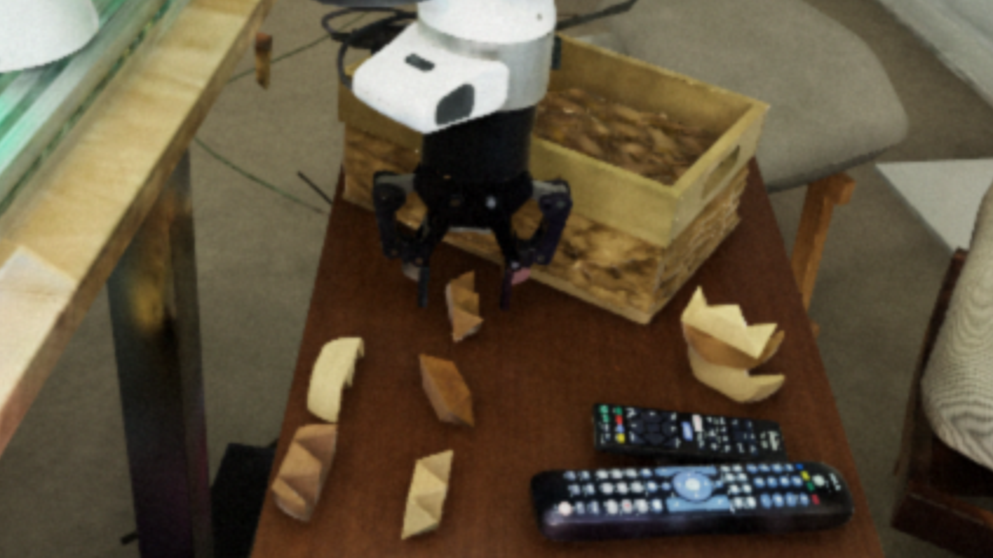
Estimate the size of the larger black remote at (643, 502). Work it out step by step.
Real size ≈ 20.6 cm
Endpoints: (530, 507), (851, 495)
Size in pixels = sqrt((851 - 530)^2 + (507 - 495)^2) = 321 px
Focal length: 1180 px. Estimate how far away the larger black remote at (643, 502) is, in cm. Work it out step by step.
Distance from the camera = focal length * real size / size in pixels = 1180 * 20.6 / 321 = 75.7 cm
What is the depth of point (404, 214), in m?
0.973
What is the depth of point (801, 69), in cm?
169.8
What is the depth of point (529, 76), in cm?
73.8
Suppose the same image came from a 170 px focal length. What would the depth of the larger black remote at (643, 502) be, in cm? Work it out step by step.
Distance from the camera = focal length * real size / size in pixels = 170 * 20.6 / 321 = 10.9 cm
